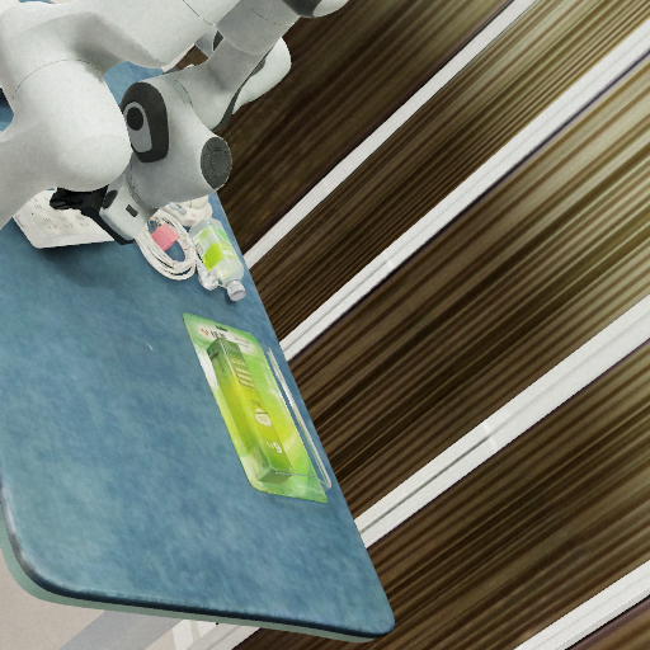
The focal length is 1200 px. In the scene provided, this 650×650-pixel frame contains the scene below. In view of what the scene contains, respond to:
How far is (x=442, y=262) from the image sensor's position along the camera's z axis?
8.004 ft

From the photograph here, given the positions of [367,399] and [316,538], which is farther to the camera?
[367,399]

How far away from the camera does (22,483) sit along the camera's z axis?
1.477m

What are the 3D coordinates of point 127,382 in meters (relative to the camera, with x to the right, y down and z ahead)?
(-0.293, 0.086, 1.786)

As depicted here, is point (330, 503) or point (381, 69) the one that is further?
point (381, 69)

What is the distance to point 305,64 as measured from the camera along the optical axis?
9.184ft

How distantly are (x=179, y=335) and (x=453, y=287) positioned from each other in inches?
25.46

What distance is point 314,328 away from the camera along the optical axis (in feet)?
8.593

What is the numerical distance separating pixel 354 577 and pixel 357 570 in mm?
20

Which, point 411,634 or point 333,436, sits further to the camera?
point 333,436

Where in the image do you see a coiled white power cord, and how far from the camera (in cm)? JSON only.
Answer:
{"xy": [187, 243], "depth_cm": 218.3}

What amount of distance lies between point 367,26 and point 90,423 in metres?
1.432

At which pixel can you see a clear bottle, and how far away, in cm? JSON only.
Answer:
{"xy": [222, 255], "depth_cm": 218.1}

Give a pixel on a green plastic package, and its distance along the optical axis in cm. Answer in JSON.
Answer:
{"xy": [258, 434], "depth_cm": 189.5}

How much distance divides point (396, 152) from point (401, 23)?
296mm

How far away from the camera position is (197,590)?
5.231 ft

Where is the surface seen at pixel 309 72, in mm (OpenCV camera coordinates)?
(-37, -589, 2814)

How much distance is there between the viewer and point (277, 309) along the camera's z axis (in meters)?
2.866

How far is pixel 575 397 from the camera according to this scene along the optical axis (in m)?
2.099

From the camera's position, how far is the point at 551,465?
2035 mm
